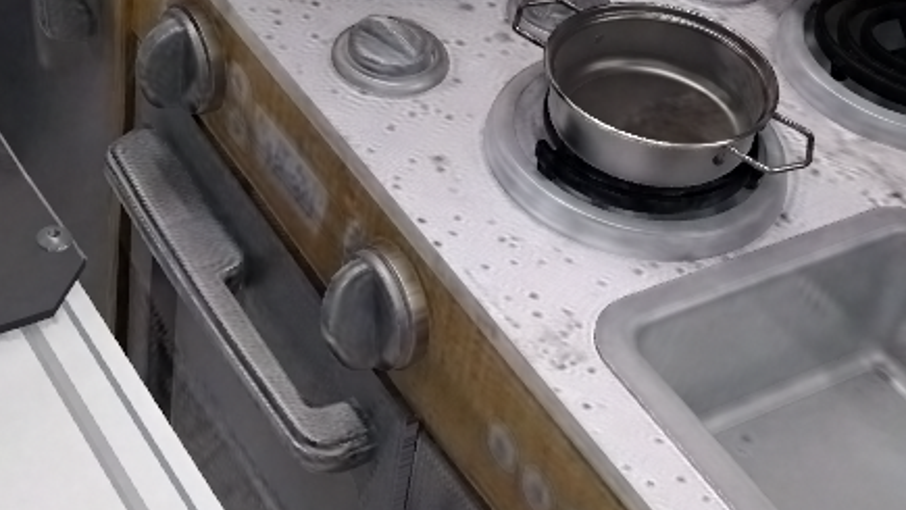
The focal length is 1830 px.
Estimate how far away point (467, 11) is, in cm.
86.6
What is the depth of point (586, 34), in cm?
79.3
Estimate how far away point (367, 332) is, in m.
0.776
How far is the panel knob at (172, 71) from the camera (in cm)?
93.3
